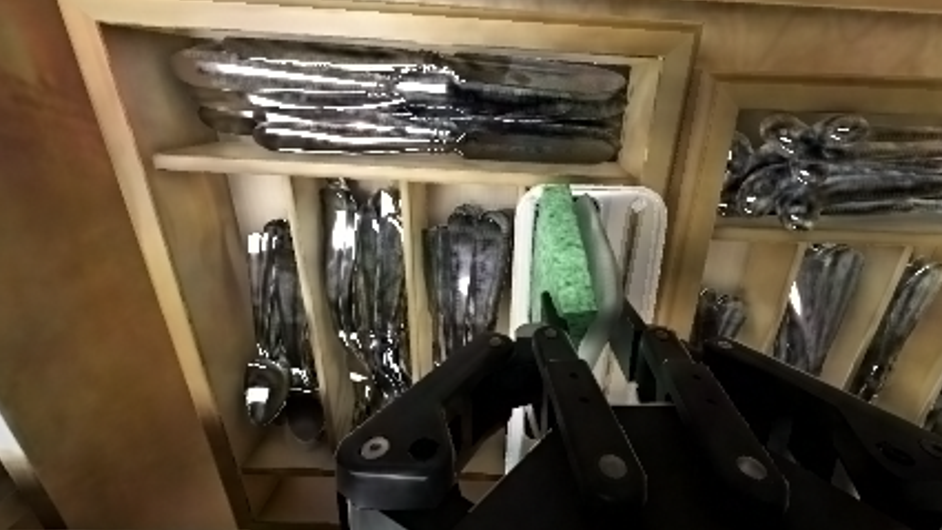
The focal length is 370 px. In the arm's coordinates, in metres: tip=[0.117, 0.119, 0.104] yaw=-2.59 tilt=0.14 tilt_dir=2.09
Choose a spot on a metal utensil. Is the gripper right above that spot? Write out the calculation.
Metal utensil: at (841, 189)
Spot straight below the gripper: (564, 254)
Gap right in the picture ≈ 0.150 m
Gap up in the picture ≈ 0.050 m
Picture right, in the arm's axes = (cos(yaw), sin(yaw)) = (cos(-2.59), sin(-2.59)) = (-0.852, -0.524)
Picture up, in the arm's axes = (-sin(yaw), cos(yaw)) = (0.524, -0.852)
Move = gap right × picture right + gap up × picture up = 0.150 × (-0.852, -0.524) + 0.050 × (0.524, -0.852) = (-0.102, -0.121) m
Goal = tip + move = (0.117, 0.119) + (-0.102, -0.121) = (0.015, -0.002) m
Length of the move = √((-0.102)² + (-0.121)²) = 0.158 m
Lined up (within 0.02 m)? 0.158 ≥ 0.02, so no
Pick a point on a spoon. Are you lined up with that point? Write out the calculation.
Spoon: at (262, 386)
Spot straight below the gripper: (564, 254)
Gap right in the picture ≈ -0.216 m
Gap up in the picture ≈ -0.121 m
Picture right, in the arm's axes = (cos(yaw), sin(yaw)) = (cos(-2.59), sin(-2.59)) = (-0.852, -0.524)
Picture up, in the arm's axes = (-sin(yaw), cos(yaw)) = (0.524, -0.852)
Move = gap right × picture right + gap up × picture up = -0.216 × (-0.852, -0.524) + (-0.121) × (0.524, -0.852) = (0.121, 0.216) m
Goal = tip + move = (0.117, 0.119) + (0.121, 0.216) = (0.238, 0.335) m
Length of the move = √(0.121² + 0.216²) = 0.248 m
Lined up (within 0.02 m)? 0.248 ≥ 0.02, so no
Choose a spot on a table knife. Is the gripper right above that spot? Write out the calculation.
Table knife: at (426, 83)
Spot straight below the gripper: (564, 254)
Gap right in the picture ≈ -0.083 m
Gap up in the picture ≈ 0.097 m
Picture right, in the arm's axes = (cos(yaw), sin(yaw)) = (cos(-2.59), sin(-2.59)) = (-0.852, -0.524)
Picture up, in the arm's axes = (-sin(yaw), cos(yaw)) = (0.524, -0.852)
Move = gap right × picture right + gap up × picture up = -0.083 × (-0.852, -0.524) + 0.097 × (0.524, -0.852) = (0.122, -0.039) m
Goal = tip + move = (0.117, 0.119) + (0.122, -0.039) = (0.239, 0.080) m
Length of the move = √(0.122² + (-0.039)²) = 0.128 m
Lined up (within 0.02 m)? 0.128 ≥ 0.02, so no
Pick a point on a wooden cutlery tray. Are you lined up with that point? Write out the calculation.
Wooden cutlery tray: at (191, 225)
Spot straight below the gripper: (564, 254)
Gap right in the picture ≈ -0.228 m
Gap up in the picture ≈ 0.011 m
Picture right, in the arm's axes = (cos(yaw), sin(yaw)) = (cos(-2.59), sin(-2.59)) = (-0.852, -0.524)
Picture up, in the arm's axes = (-sin(yaw), cos(yaw)) = (0.524, -0.852)
Move = gap right × picture right + gap up × picture up = -0.228 × (-0.852, -0.524) + 0.011 × (0.524, -0.852) = (0.200, 0.110) m
Goal = tip + move = (0.117, 0.119) + (0.200, 0.110) = (0.317, 0.229) m
Length of the move = √(0.200² + 0.110²) = 0.228 m
Lined up (within 0.02 m)? 0.228 ≥ 0.02, so no
